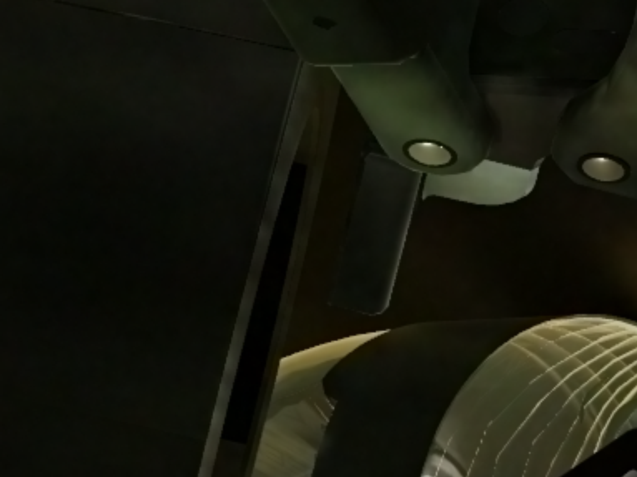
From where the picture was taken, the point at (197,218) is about 47.2 centimetres away.
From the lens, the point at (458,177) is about 45.3 centimetres away.
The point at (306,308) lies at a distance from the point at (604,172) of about 21.5 centimetres.
